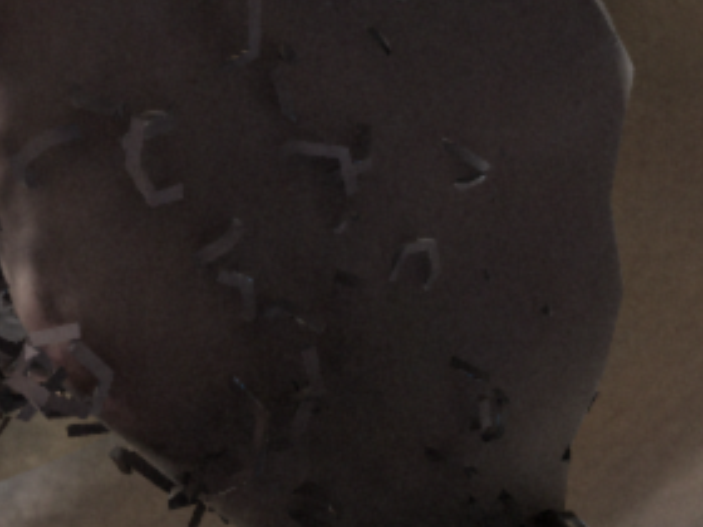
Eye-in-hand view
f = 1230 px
1. Give me the depth of the dark ragged slab at (370, 76). Measure in mm. Answer in a sentence.
Measured from the camera, the dark ragged slab at (370, 76) is 73 millimeters away.
2. How far off is the surface at (666, 21) from whoever took this picture? Measure in mm. Answer in a sentence.
The distance between the lens and the surface at (666, 21) is 142 millimeters.
3. I want to know how far the surface at (31, 279) is from the camera. Measure in mm. Answer in a sentence.
From the lens, the surface at (31, 279) is about 61 millimeters away.
4. Which is nearer in depth, the surface at (23, 508) or the surface at (390, 21)? Answer in a sentence.
Looking at the surface at (23, 508) and the surface at (390, 21), the camera sits closer to the surface at (390, 21).
5. What is the depth value of the surface at (676, 146)? Measure in mm. Answer in a sentence.
In camera coordinates, the surface at (676, 146) has a depth of 146 millimeters.
